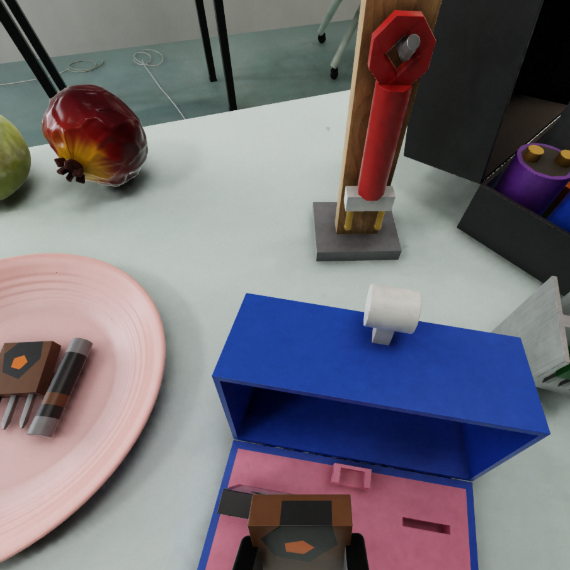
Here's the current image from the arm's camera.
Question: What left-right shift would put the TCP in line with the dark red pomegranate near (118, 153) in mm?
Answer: Left: 162 mm

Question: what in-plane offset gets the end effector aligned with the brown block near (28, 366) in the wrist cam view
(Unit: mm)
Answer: Left: 179 mm, up: 37 mm

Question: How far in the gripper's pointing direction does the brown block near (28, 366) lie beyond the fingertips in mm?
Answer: Around 102 mm

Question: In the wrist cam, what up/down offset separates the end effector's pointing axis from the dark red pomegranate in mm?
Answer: Up: 195 mm

